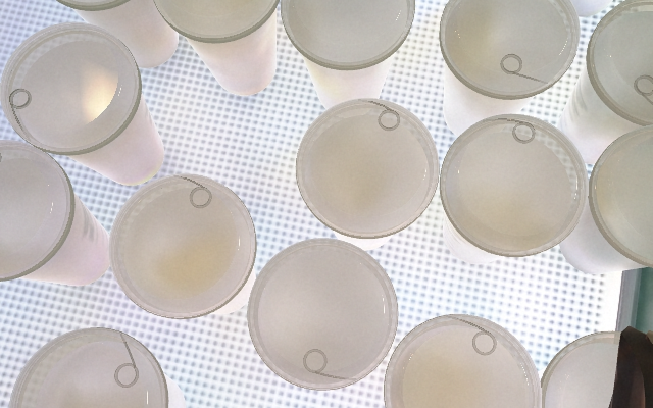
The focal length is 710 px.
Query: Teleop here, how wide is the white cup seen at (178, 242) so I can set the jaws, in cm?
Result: 9.2cm.
